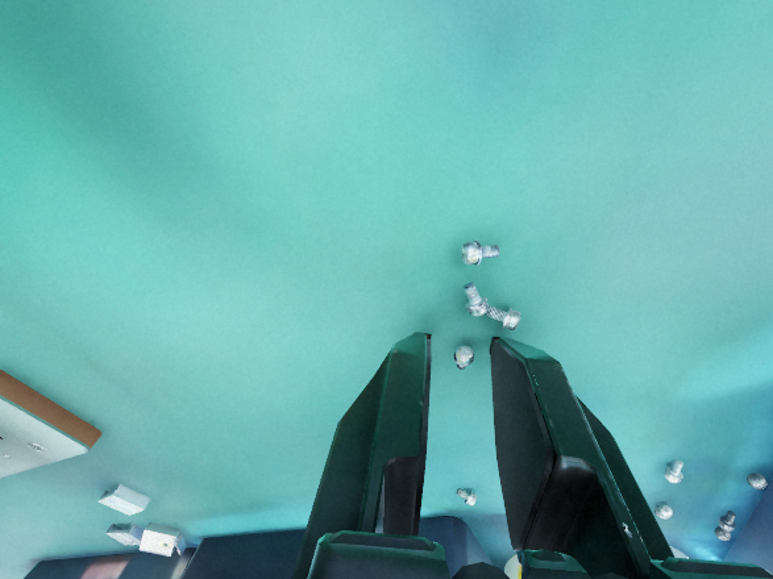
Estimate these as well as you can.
Q1. I need to point straight at the spot at pixel (228,377). How much left/right, how much up/down?
[A] 7.7cm left and 2.0cm down
[B] 7.7cm right and 2.0cm down
A1. [A]

Q2. I need to point straight at the spot at pixel (693,530). How much left/right, how much up/down?
[A] 11.2cm left and 11.0cm down
[B] 11.2cm left and 11.0cm up
[C] 11.2cm right and 11.0cm down
[D] 11.2cm right and 11.0cm up
A2. [C]

Q3. Would the hand remain short of the spot at pixel (693,530) following a 4cm forward move along its axis?
[A] Yes
[B] No
A3. [B]

Q4. How far forward, along the gripper's axis, is the spot at pixel (228,377) from the tips of the jaws?
A4. 0.5cm

